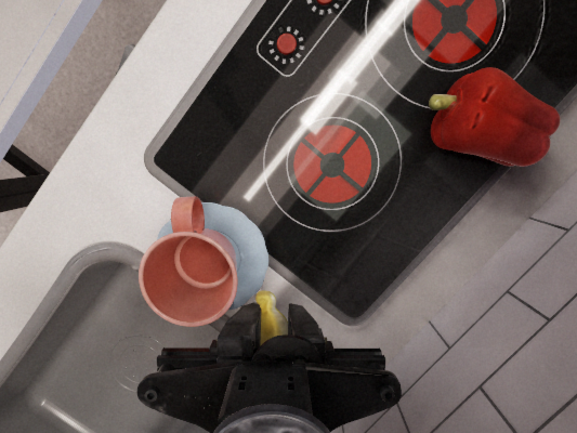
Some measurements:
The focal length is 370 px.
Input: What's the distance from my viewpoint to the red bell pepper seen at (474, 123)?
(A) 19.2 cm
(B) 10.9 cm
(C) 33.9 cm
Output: A
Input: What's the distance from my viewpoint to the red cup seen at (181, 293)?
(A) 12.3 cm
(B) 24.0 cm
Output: B
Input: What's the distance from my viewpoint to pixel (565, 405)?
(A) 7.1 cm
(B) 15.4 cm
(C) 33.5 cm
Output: B
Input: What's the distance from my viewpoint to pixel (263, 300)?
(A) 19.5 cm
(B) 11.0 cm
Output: A
